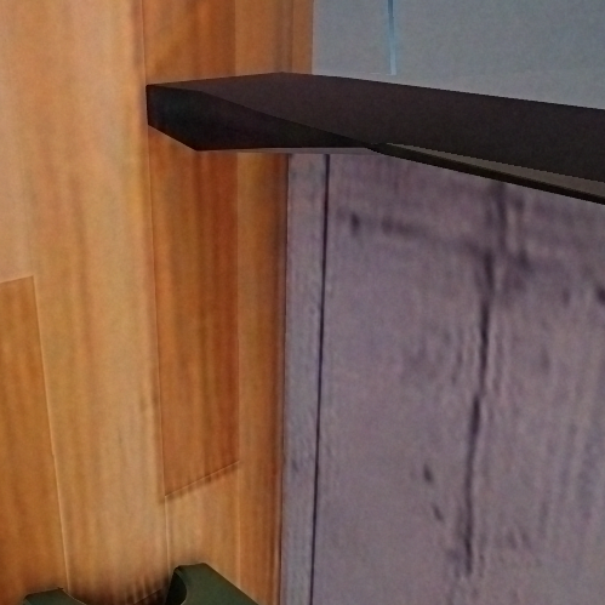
how much further back is the surface at column 260, row 471 compared to the surface at column 205, row 153
Measure in mm.
49mm.
Give me the depth of the surface at column 28, row 320. Measure in mm.
171mm.
What is the true 3D distance from the surface at column 26, row 308 to the surface at column 159, row 29, in mm?
70mm.
